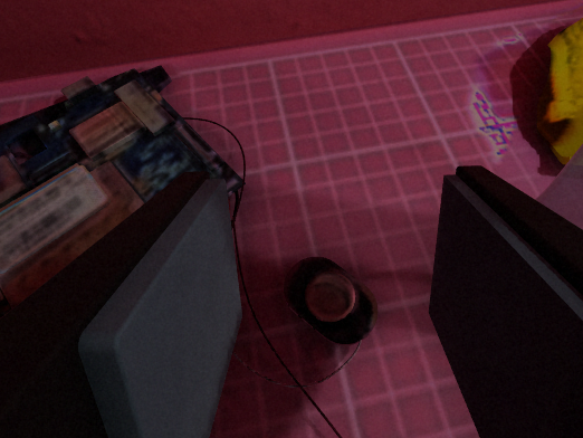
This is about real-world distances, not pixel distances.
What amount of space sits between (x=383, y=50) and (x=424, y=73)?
0.019m

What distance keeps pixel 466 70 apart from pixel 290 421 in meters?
0.128

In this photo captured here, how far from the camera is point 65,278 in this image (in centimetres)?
3.7

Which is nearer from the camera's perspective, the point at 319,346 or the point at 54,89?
the point at 319,346

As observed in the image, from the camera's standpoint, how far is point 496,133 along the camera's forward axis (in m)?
0.121

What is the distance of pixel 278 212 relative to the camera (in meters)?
0.114

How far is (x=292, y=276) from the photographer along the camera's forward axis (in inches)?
3.93

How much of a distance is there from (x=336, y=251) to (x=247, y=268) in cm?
2.5

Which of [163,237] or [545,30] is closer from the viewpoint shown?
[163,237]

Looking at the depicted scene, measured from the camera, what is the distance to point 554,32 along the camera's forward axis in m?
0.142

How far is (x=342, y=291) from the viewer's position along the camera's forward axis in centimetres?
9.5

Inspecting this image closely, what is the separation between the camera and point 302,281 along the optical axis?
9.9cm

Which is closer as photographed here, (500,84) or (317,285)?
(317,285)

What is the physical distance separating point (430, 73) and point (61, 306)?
139mm

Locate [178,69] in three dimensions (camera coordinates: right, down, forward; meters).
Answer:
(-0.042, -0.056, 0.147)

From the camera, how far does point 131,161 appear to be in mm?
121

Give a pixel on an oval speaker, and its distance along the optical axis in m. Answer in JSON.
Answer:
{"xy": [356, 315], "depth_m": 0.093}

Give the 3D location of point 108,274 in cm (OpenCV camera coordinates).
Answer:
(-1.7, 0.5, 3.7)
